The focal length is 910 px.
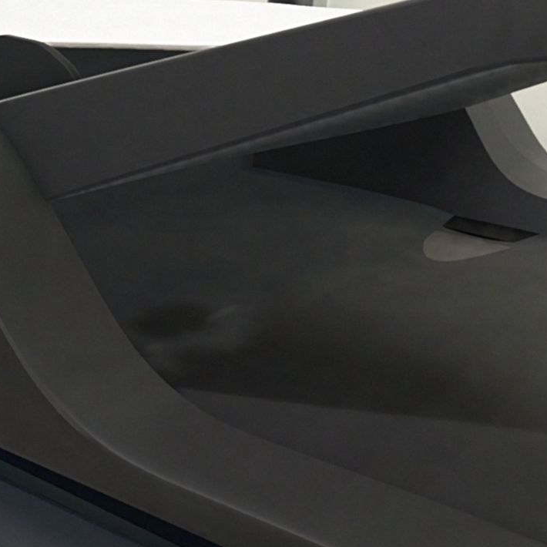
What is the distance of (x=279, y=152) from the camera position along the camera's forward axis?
17.03 inches

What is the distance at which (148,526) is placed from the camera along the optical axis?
17.2 centimetres

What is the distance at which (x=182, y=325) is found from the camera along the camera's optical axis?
250mm

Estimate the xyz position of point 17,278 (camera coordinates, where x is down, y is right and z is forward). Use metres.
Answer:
(0.001, -0.046, 0.160)

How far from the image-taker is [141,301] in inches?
10.38

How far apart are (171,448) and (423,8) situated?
81 mm

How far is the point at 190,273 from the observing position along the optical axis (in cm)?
29.0

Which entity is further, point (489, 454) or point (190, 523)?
point (489, 454)

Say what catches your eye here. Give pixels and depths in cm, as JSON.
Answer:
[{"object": "white paper sheet", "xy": [1, 0], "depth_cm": 38.8}]

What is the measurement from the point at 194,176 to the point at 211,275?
11.8cm

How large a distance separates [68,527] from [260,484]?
0.159 feet

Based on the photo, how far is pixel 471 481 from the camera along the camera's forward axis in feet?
0.563

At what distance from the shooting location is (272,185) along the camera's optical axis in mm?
410

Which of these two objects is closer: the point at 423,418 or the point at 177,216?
the point at 423,418

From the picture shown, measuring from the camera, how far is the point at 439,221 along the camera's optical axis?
387mm

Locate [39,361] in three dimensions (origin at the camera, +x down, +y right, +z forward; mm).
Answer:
(16, -41, 156)

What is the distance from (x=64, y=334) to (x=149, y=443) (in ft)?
0.085

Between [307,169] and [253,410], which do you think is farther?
[307,169]
